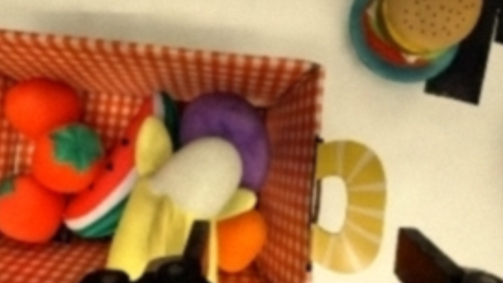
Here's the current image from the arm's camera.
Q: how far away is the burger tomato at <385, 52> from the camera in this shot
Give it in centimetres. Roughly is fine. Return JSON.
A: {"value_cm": 31}
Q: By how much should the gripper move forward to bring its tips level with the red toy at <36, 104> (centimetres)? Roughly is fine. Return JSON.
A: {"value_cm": 12}
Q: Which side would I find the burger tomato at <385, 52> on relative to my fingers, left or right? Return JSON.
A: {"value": "right"}
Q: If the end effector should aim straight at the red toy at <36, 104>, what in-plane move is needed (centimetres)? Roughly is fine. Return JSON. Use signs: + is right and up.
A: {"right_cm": -18, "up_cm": 4}
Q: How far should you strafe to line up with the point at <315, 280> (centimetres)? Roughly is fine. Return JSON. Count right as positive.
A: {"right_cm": 4}
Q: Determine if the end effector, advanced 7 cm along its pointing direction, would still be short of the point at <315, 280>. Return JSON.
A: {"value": true}
